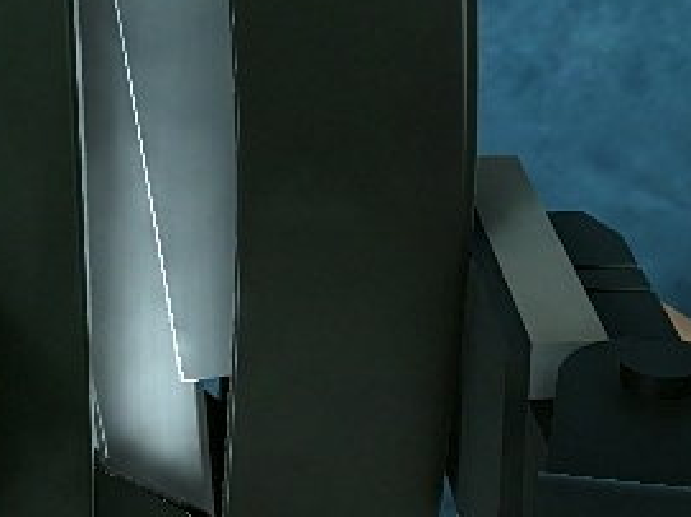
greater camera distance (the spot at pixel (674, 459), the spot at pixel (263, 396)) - the spot at pixel (263, 396)
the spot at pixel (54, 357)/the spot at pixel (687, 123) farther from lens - the spot at pixel (687, 123)
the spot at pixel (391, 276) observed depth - 13.8 centimeters
